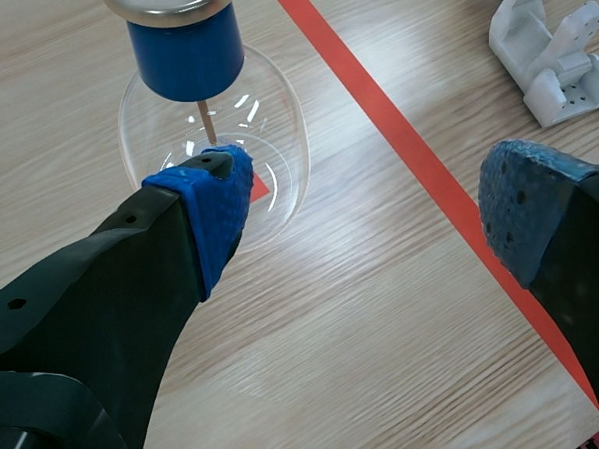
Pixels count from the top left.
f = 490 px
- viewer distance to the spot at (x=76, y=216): 28.8 cm.
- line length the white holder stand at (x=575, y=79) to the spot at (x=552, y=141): 4.6 cm.
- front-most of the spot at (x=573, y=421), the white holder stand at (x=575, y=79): The spot at (x=573, y=421).
